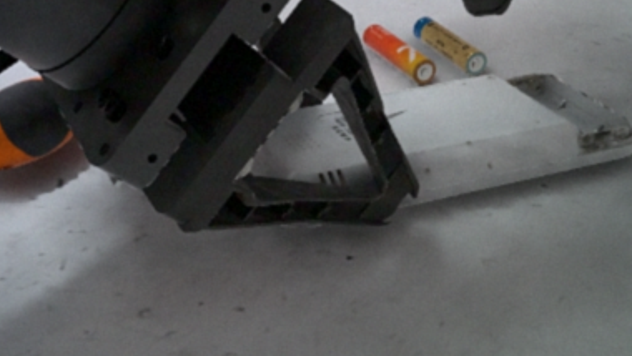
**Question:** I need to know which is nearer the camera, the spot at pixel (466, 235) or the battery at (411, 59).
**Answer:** spot at pixel (466, 235)

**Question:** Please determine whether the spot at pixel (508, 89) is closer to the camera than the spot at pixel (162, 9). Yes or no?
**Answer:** No.

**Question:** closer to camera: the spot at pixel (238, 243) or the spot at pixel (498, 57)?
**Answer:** spot at pixel (238, 243)

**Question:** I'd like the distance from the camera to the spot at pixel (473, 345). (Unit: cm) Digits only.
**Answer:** 26.7

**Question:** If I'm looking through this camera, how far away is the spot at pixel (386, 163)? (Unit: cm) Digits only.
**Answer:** 30.4

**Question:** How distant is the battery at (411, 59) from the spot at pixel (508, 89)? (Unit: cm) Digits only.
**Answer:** 5.4

